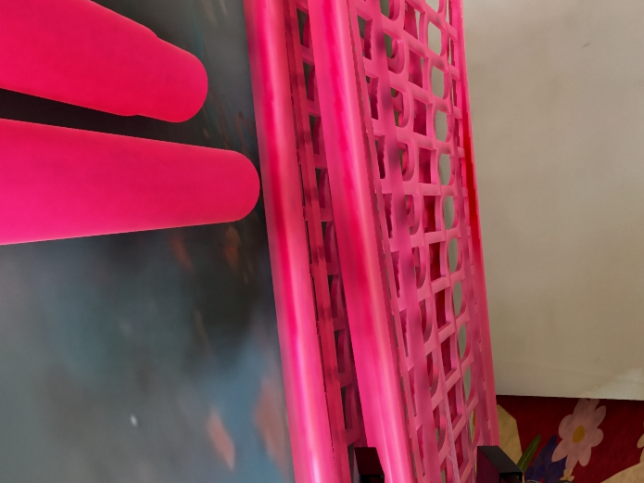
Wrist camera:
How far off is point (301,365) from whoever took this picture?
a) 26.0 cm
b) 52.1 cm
a

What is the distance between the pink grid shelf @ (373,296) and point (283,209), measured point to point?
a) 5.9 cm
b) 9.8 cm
a

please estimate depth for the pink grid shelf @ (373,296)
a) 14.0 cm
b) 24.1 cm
b

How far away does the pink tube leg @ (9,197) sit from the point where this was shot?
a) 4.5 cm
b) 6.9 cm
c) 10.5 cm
c

